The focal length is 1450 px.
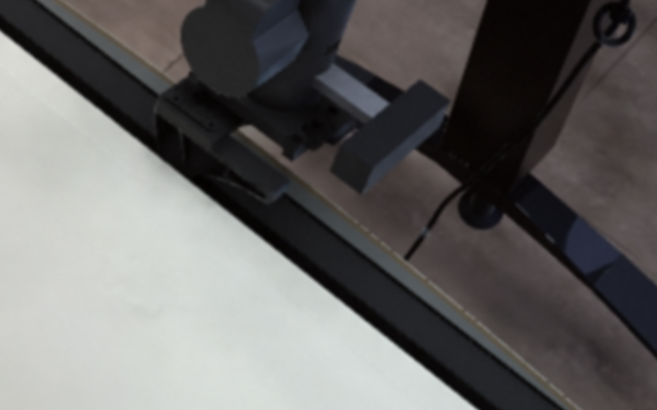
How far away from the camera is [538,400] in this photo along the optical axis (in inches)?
37.01

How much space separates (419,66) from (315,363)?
1221 mm

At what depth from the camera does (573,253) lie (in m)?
1.732

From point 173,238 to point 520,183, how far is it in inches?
34.84

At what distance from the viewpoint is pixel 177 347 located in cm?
87.7

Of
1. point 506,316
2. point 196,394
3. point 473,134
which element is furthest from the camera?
point 506,316

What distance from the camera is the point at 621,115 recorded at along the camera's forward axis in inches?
80.82

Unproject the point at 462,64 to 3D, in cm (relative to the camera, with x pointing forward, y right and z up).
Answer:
(206.9, 19.1, 20.0)

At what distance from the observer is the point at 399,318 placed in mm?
956

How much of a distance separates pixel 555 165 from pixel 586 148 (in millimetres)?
54

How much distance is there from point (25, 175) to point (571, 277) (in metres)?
1.119

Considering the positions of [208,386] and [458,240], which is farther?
[458,240]

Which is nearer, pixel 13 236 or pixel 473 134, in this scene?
pixel 13 236

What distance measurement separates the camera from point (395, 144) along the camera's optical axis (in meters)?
0.883

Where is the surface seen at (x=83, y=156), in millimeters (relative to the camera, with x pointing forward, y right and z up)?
(937, -160, 31)

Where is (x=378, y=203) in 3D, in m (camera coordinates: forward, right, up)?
(1.938, 0.067, 0.001)

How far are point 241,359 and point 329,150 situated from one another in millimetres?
1109

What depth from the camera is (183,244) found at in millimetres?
912

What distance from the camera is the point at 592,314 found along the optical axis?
189.0 cm

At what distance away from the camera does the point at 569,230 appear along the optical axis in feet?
5.702

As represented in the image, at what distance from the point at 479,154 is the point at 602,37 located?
1.277 ft

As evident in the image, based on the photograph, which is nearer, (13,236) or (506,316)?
(13,236)

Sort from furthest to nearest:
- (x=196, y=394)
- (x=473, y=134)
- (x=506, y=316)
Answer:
1. (x=506, y=316)
2. (x=473, y=134)
3. (x=196, y=394)
